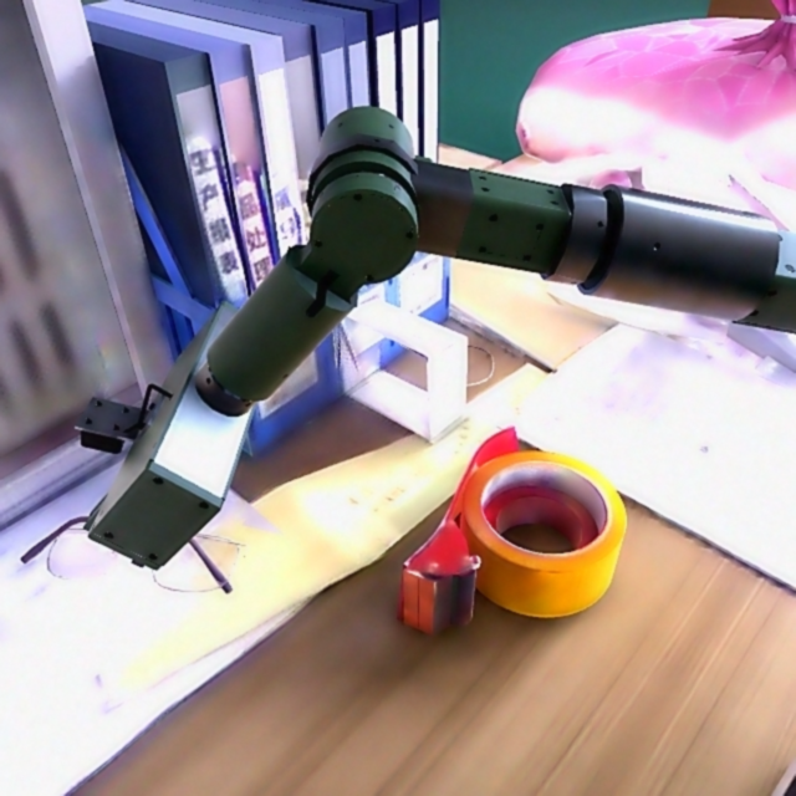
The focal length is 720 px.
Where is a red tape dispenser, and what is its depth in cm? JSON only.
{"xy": [505, 578], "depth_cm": 47.7}
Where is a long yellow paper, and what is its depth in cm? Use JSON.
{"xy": [371, 488], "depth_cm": 58.9}
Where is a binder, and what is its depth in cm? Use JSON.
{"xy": [268, 86], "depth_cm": 49.2}
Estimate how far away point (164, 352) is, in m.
0.617
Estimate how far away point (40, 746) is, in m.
0.427
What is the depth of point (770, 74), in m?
0.984
